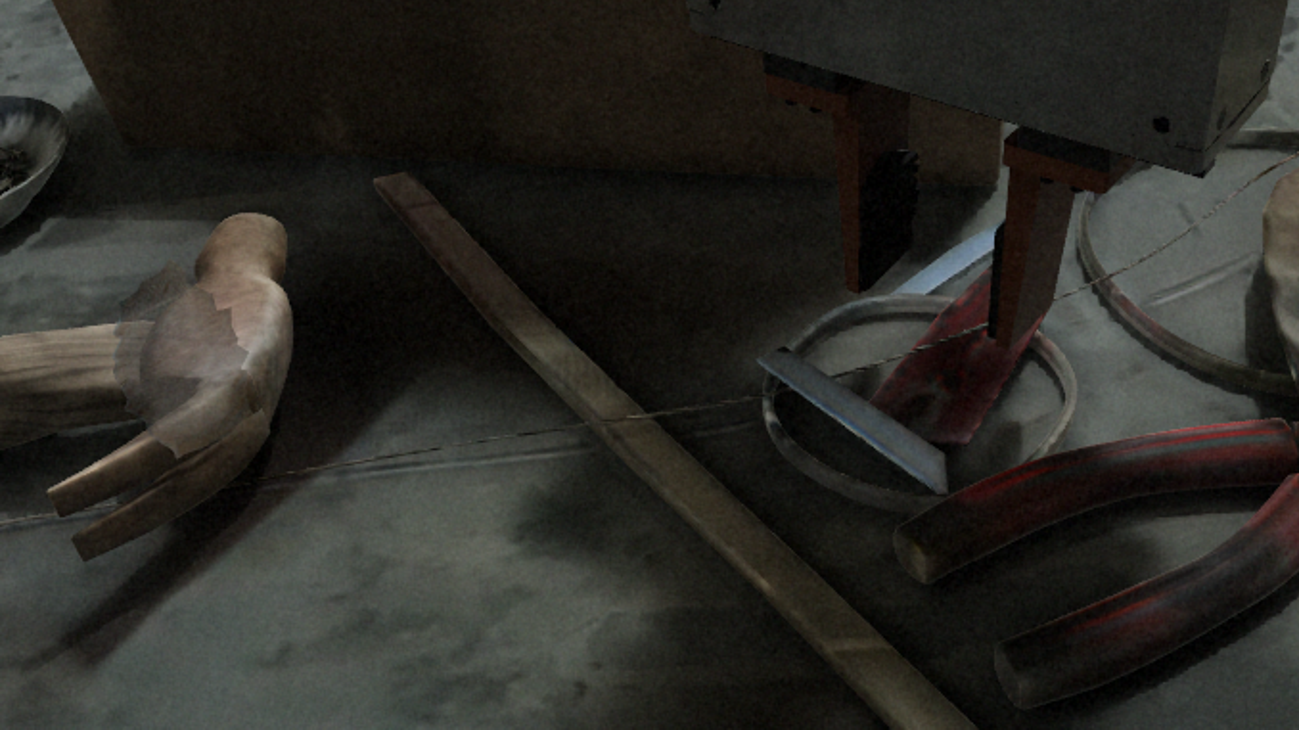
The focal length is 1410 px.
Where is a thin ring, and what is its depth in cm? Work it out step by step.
Location: (1240, 374)
Edge pixels: (1103, 296), (1289, 396)
Size in the image = √((1289 - 1103)² + (396 - 296)²) = 211 px
Real size ≈ 6.6 cm
Distance from the camera = focal length × real size / size in the image = 1410 × 6.6 / 211 = 44.1 cm
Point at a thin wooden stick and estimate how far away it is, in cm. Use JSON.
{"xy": [889, 667], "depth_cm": 34.2}
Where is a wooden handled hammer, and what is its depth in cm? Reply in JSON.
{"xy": [200, 378], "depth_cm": 37.4}
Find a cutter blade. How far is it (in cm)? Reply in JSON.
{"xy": [842, 410], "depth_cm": 41.2}
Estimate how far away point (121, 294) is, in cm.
50.1
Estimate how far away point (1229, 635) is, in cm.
35.0
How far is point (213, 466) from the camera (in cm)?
39.3
